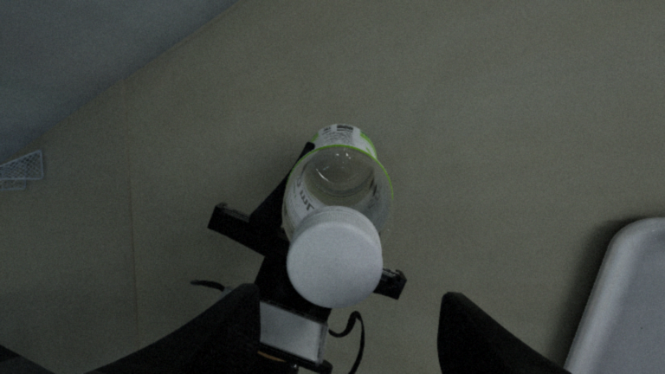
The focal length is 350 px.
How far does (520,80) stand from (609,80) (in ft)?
0.203

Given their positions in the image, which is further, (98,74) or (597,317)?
(98,74)

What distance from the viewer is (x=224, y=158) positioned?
0.554 meters

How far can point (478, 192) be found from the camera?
331mm

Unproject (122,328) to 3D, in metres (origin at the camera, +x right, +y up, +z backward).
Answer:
(-0.451, -0.304, -0.760)

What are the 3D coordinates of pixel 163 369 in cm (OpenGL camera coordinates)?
(-3.3, -3.5, -6.9)

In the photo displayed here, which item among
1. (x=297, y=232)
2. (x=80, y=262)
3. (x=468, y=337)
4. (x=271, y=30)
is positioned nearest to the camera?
(x=468, y=337)

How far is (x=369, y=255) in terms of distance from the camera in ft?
0.461

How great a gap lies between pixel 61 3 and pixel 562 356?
2.353ft

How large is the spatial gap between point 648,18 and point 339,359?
43.4 centimetres

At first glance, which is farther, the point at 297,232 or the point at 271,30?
the point at 271,30

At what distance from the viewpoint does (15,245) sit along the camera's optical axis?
49.21 inches

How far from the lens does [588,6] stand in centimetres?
28.0

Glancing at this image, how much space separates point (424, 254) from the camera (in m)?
0.363

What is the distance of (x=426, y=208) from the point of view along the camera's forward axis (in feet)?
1.184

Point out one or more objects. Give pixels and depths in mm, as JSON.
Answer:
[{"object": "white bottle cap", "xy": [352, 260], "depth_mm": 141}, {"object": "clear bottle", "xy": [336, 154], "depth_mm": 198}]

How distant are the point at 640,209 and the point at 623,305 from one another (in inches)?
2.90

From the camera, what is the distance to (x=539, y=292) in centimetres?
30.3
